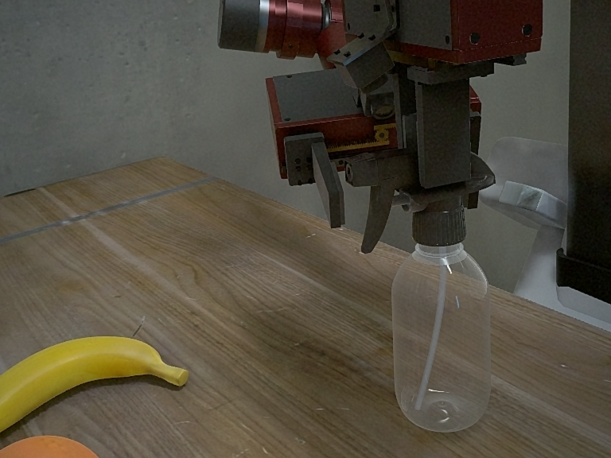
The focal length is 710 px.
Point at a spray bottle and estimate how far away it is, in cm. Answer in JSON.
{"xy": [451, 373], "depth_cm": 42.7}
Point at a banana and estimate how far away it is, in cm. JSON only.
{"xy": [36, 386], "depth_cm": 52.1}
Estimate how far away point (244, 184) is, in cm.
136.5
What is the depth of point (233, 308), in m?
0.657
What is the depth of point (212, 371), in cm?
55.8
